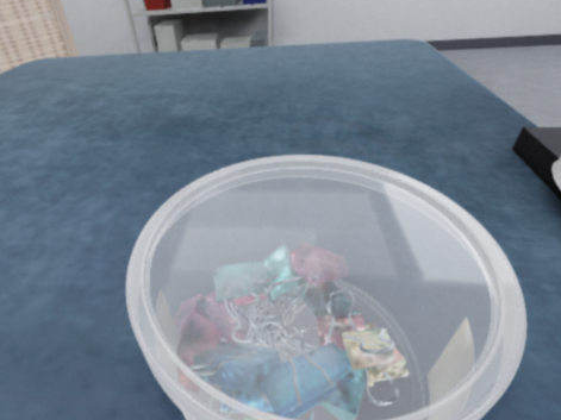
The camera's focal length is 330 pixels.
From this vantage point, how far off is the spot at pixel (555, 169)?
9.1 inches
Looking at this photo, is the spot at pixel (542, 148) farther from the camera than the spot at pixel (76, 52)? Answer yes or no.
no
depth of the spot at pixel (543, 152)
9.9 inches
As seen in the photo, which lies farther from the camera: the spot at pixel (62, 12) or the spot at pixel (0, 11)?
the spot at pixel (62, 12)
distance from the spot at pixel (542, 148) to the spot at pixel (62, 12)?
44.6 inches
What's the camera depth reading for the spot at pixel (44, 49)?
33.0 inches
